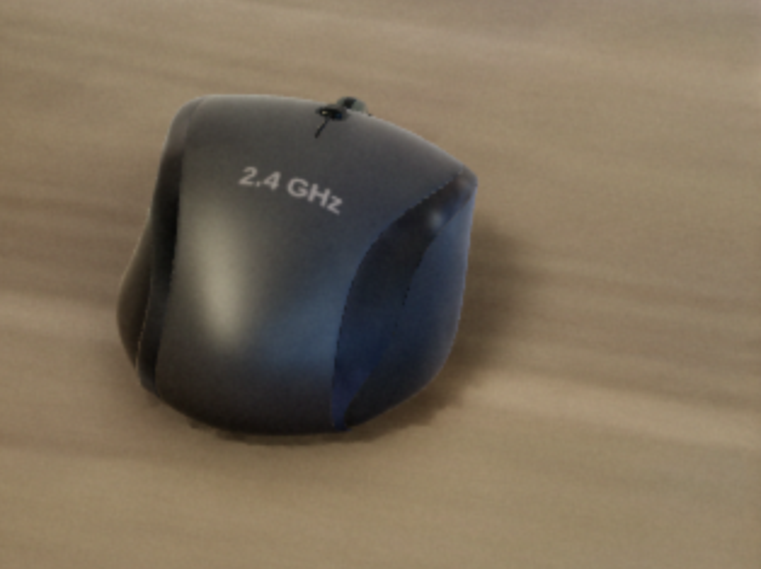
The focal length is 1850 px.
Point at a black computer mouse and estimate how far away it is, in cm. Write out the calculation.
Position in the image: (301, 274)
Edges: (136, 245), (464, 287)
Span in the image = sqrt((464 - 136)^2 + (287 - 245)^2) = 331 px
Physical span: about 6.4 cm
Distance from the camera = focal length * physical span / span in the image = 1850 * 6.4 / 331 = 35.8 cm
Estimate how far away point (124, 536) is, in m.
0.32
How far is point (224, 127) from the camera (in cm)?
36.7
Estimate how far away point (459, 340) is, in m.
0.37
